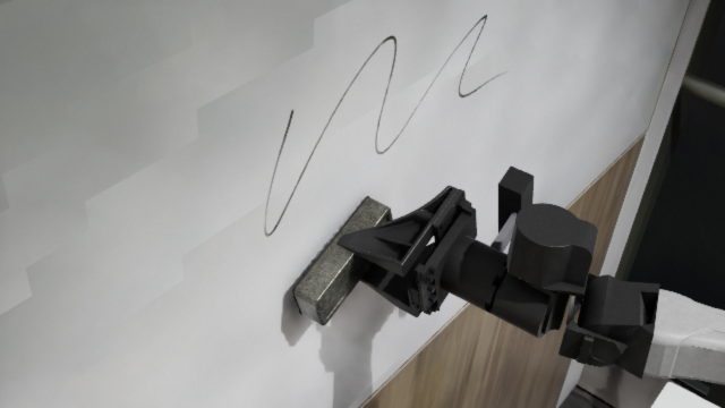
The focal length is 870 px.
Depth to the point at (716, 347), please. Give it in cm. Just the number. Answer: 73.0
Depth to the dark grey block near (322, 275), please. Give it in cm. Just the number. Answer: 81.8
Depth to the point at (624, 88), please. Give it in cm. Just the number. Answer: 142.1
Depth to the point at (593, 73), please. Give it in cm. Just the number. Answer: 125.6
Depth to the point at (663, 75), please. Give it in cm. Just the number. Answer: 157.6
